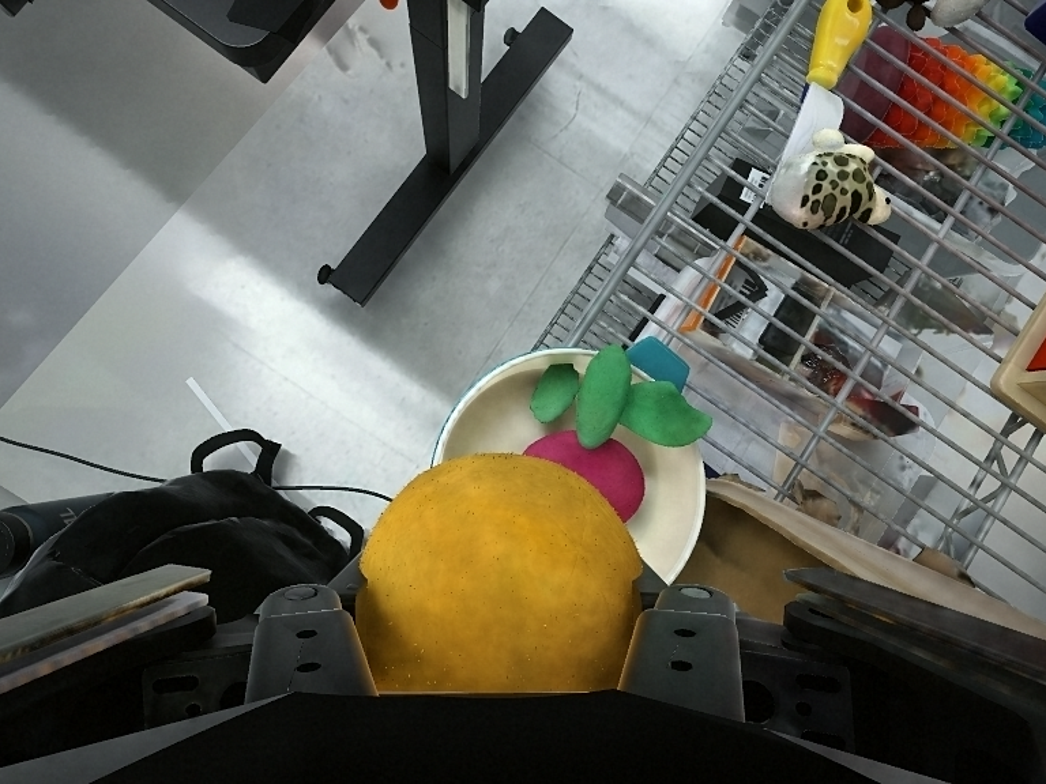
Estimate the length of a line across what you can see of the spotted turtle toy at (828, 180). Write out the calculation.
Physical span: about 5.3 cm
Endpoints: (824, 127), (832, 224)
Span in pixels = sqrt((832 - 824)^2 + (224 - 127)^2) = 97 px
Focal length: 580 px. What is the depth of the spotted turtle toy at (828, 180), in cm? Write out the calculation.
Distance = focal length * physical span / span in pixels = 580 * 5.3 / 97 = 31.7 cm
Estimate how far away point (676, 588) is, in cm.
9.8
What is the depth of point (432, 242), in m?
1.072
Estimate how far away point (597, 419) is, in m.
0.255
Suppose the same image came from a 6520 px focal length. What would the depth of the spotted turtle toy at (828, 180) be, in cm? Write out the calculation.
Distance = focal length * physical span / span in pixels = 6520 * 5.3 / 97 = 356.2 cm
